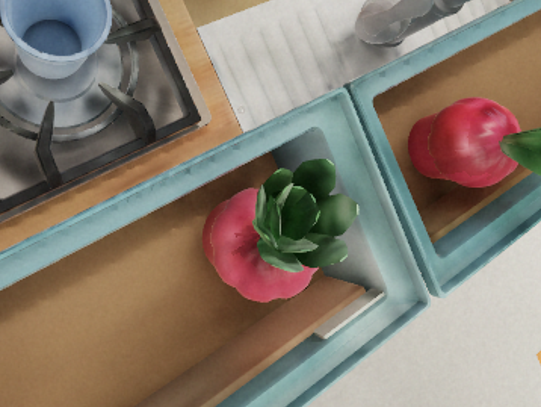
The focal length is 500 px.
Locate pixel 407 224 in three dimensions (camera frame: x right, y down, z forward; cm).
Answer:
(5.7, 0.7, 21.6)

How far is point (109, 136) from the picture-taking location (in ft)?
1.001

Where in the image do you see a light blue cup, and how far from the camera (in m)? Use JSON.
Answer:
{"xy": [68, 15], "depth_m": 0.270}

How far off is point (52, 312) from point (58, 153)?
12.5cm

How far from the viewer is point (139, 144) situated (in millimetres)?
303

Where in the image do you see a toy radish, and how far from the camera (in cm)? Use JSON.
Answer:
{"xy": [245, 241], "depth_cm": 18.5}

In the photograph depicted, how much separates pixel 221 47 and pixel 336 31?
10.3 cm

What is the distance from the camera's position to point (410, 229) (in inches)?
8.51

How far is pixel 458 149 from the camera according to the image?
0.242 meters

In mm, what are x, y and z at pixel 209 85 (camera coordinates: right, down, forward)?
(-45, -86, 347)

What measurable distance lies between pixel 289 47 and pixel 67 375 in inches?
10.76

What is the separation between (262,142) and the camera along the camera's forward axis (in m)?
0.191

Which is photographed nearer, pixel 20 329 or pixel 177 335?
pixel 20 329

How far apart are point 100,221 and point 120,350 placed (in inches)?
2.85

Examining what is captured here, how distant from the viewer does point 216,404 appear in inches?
7.76

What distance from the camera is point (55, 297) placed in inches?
7.89

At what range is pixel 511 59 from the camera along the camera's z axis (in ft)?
1.033
